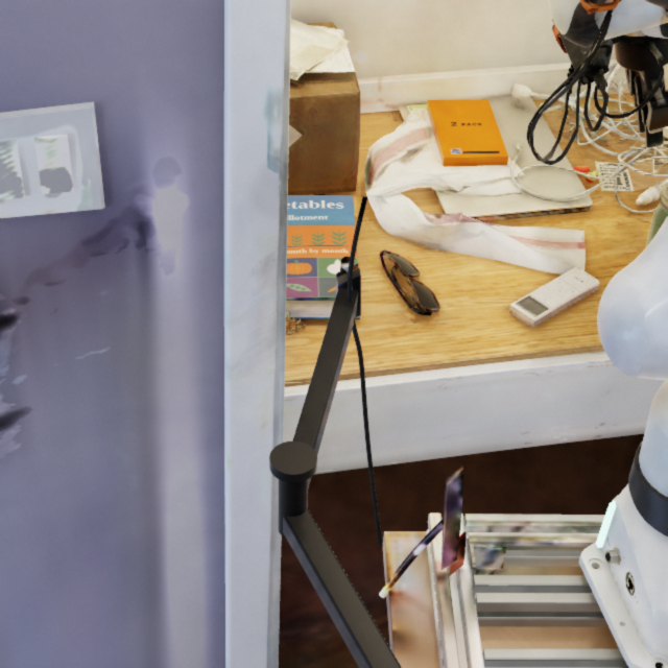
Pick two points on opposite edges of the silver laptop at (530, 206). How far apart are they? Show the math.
Physical size ≈ 21.6 cm
Edges: (439, 204), (589, 208)
Size in pixels = sqrt((589 - 439)^2 + (208 - 204)^2) = 150 px
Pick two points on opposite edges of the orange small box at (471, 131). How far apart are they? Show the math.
Physical size ≈ 9.9 cm
Edges: (434, 133), (499, 131)
Size in pixels = sqrt((499 - 434)^2 + (133 - 131)^2) = 65 px
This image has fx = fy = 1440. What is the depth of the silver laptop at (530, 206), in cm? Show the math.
Distance from the camera = focal length * physical size / size in pixels = 1440 * 21.6 / 150 = 207.4 cm
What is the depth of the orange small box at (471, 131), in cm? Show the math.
Distance from the camera = focal length * physical size / size in pixels = 1440 * 9.9 / 65 = 219.3 cm
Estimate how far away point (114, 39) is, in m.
1.297
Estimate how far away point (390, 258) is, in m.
1.925
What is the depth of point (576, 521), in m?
1.560
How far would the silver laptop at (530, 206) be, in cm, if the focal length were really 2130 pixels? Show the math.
Distance from the camera = focal length * physical size / size in pixels = 2130 * 21.6 / 150 = 306.7 cm
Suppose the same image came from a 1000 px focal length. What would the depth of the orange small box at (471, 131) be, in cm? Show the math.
Distance from the camera = focal length * physical size / size in pixels = 1000 * 9.9 / 65 = 152.3 cm
